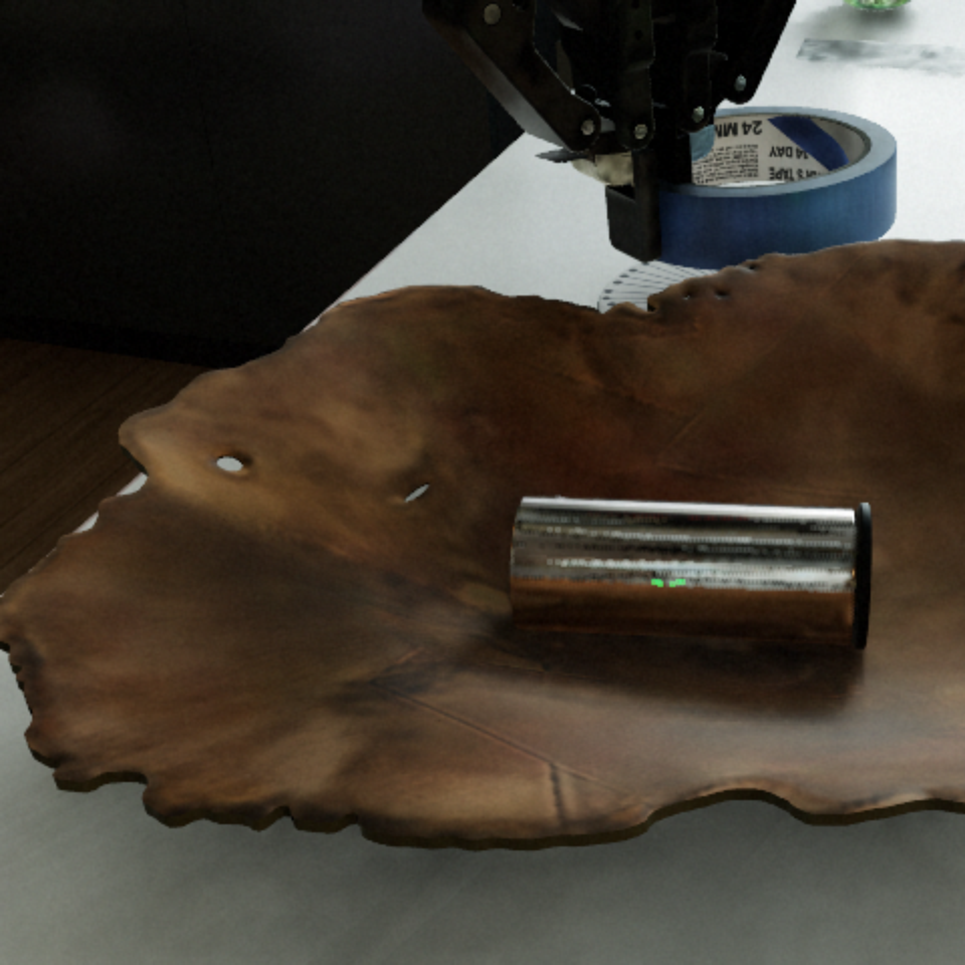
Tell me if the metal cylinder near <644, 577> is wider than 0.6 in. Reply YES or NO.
YES
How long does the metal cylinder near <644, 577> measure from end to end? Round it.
3 in
